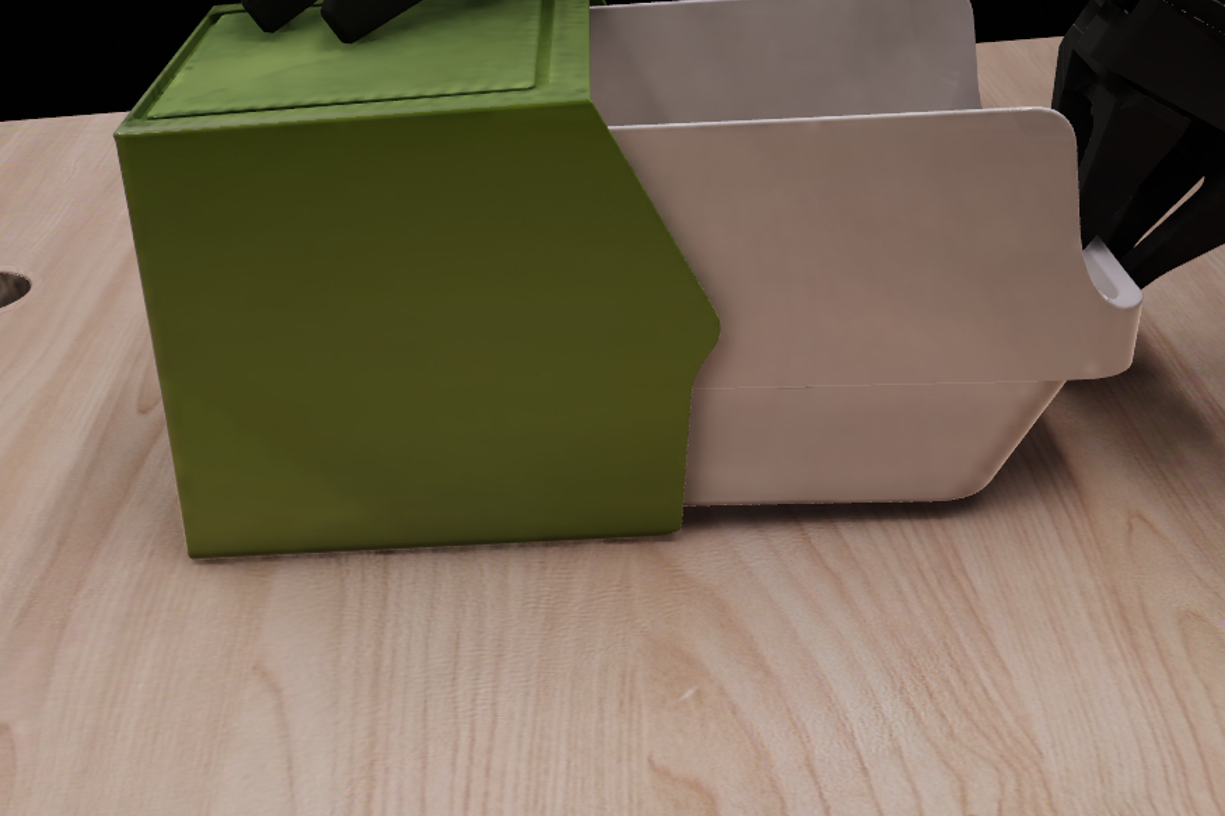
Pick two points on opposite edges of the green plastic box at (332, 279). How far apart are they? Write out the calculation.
Physical size ≈ 14.1 cm
Edges: (142, 295), (680, 250)
Size in pixels = sqrt((680 - 142)^2 + (295 - 250)^2) = 540 px
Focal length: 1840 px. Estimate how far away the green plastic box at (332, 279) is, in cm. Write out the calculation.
Depth = focal length * physical size / size in pixels = 1840 * 14.1 / 540 = 48.0 cm
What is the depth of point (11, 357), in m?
0.67
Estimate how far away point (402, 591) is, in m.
0.49
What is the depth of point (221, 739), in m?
0.43
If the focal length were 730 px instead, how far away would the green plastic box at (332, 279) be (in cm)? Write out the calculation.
Depth = focal length * physical size / size in pixels = 730 * 14.1 / 540 = 19.1 cm
